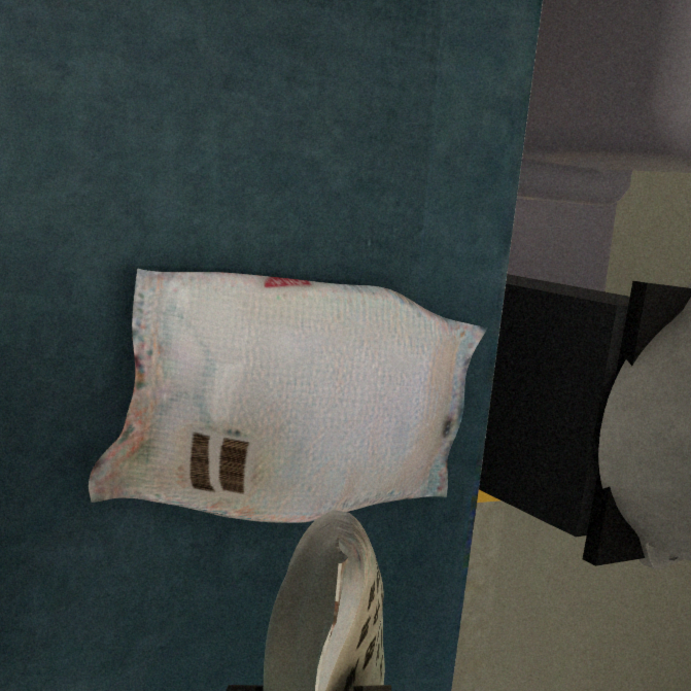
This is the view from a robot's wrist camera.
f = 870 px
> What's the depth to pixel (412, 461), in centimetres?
It's 40 centimetres away.
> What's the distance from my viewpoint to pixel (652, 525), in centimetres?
Estimated at 51 centimetres.
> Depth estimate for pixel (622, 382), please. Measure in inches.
20 inches, roughly.
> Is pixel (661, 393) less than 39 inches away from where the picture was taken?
yep
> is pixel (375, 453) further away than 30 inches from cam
nope
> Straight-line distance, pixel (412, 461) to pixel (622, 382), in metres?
Close to 0.16 metres.
